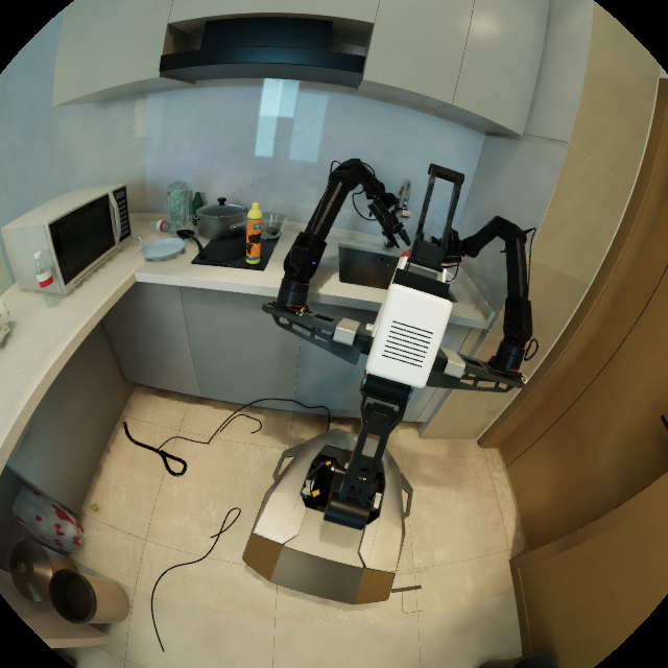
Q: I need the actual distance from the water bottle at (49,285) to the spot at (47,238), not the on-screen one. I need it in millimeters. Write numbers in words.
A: One hundred fifty-nine millimetres.
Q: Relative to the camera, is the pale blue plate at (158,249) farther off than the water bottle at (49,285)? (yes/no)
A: Yes.
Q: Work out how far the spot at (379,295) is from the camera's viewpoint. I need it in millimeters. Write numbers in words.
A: One thousand thirty-seven millimetres.
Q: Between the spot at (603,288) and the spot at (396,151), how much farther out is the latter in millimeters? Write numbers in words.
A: Three hundred forty-two millimetres.
